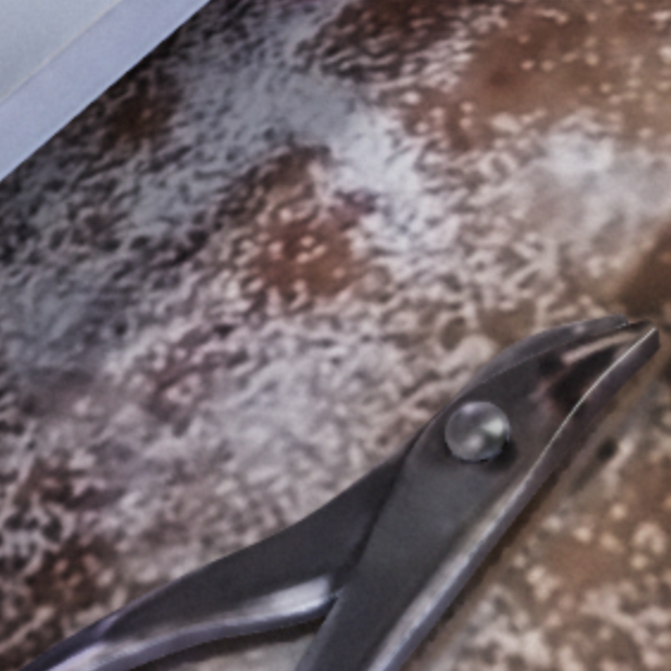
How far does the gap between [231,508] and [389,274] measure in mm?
63

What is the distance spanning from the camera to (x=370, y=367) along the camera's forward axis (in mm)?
317

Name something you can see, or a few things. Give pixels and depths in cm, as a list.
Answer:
- metal pliers (427, 522): 28.4 cm

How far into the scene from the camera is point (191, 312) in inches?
13.32

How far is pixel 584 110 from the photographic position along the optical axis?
0.337 m

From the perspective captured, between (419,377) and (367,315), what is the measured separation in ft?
0.069

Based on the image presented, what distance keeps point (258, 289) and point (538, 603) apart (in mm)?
101

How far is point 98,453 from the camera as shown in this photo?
325mm

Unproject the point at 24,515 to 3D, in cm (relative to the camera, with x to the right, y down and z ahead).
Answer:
(-6.7, 3.8, 32.2)

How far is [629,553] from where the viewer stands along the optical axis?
0.279m

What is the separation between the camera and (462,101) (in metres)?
0.349

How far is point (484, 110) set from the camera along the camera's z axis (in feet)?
1.134

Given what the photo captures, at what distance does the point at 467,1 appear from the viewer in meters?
0.366

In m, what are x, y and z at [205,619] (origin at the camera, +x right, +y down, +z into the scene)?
(-0.025, 0.055, 0.288)
